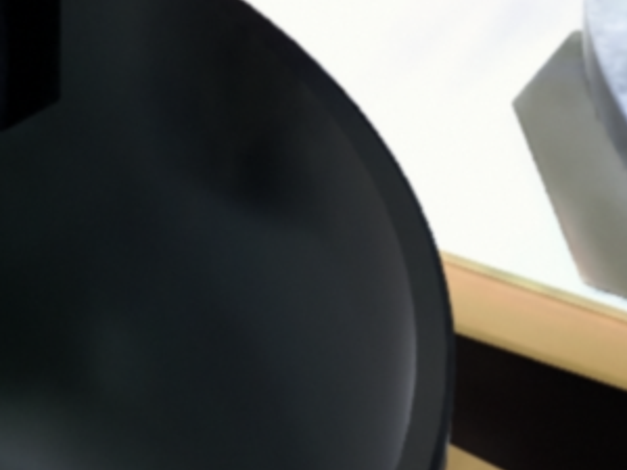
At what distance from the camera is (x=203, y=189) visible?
19.32 inches

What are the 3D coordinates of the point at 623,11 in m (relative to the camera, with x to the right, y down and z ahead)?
(0.058, -0.041, 0.806)

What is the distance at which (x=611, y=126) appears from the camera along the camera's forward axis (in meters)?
0.788

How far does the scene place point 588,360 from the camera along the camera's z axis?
0.761m

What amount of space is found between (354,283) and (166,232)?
0.141ft

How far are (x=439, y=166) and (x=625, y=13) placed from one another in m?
0.051

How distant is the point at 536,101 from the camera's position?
0.798 metres

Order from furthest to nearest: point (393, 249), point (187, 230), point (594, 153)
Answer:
point (594, 153) → point (187, 230) → point (393, 249)

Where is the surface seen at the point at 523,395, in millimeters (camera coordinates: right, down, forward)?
(39, 30, 802)

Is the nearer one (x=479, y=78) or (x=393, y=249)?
(x=393, y=249)

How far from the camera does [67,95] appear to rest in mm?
501

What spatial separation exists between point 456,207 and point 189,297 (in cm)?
27.6

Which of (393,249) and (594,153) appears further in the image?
(594,153)

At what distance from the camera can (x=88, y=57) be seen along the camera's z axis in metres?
0.496

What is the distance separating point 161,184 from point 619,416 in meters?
0.309

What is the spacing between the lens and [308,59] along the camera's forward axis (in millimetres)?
468

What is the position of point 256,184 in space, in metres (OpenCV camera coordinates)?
(-0.006, -0.006, 0.481)

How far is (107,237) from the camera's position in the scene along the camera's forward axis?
20.00 inches

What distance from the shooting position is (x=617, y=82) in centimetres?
78.8

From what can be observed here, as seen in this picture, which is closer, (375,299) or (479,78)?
(375,299)

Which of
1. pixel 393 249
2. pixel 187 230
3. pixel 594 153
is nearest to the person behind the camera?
pixel 393 249

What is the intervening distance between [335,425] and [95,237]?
48mm

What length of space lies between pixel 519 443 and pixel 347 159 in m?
0.355
